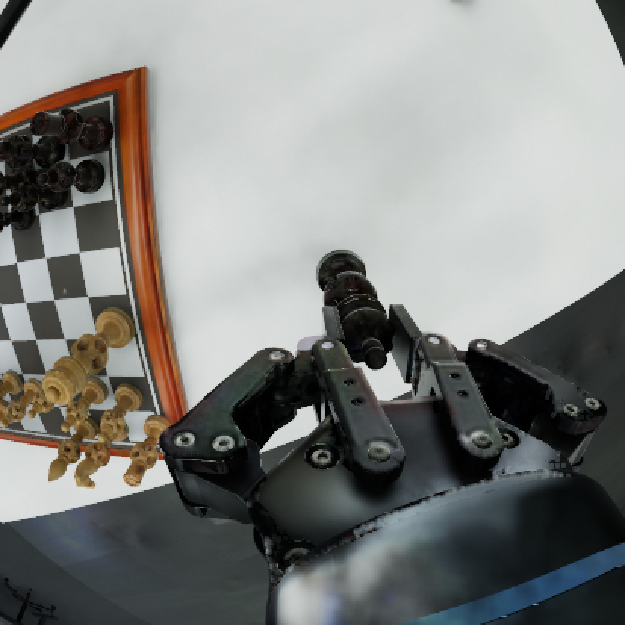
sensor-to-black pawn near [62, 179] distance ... 18.4cm
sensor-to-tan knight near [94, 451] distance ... 25.4cm
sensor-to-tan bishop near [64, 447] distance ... 25.5cm
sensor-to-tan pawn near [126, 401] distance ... 27.7cm
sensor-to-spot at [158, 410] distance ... 30.3cm
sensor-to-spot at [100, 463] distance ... 25.5cm
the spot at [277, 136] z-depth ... 24.6cm
